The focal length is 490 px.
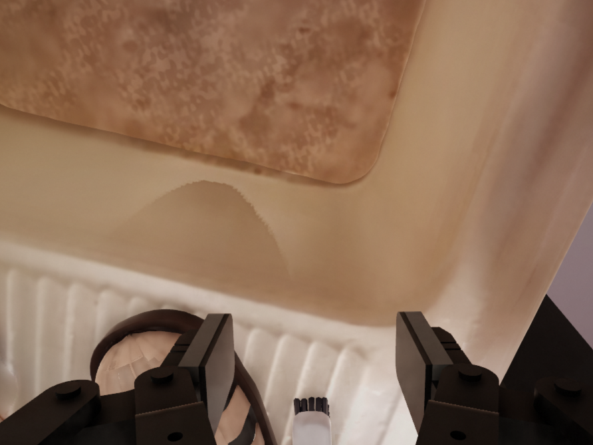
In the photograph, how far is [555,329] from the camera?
56.3 centimetres

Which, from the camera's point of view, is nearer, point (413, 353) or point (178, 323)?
point (413, 353)

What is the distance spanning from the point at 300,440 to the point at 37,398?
0.245 m

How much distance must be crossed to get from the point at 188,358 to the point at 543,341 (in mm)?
514

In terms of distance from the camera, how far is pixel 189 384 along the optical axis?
0.107 meters

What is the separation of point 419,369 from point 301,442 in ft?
0.738

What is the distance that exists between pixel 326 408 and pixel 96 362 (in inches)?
6.09

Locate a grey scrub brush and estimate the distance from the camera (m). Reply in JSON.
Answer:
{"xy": [304, 422], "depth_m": 0.313}

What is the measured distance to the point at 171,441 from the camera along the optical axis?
8.2 cm

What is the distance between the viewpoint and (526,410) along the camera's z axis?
0.337 ft

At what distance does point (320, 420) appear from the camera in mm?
314

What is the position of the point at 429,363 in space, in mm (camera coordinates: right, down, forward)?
(31, 33, 115)

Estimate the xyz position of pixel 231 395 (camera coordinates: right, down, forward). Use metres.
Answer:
(-0.044, 0.115, 0.327)

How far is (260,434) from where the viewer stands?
0.338m

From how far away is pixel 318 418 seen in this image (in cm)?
31.5

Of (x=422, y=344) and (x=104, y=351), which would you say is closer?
(x=422, y=344)

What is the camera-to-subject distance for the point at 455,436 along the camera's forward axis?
0.080 meters

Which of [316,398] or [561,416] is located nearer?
[561,416]
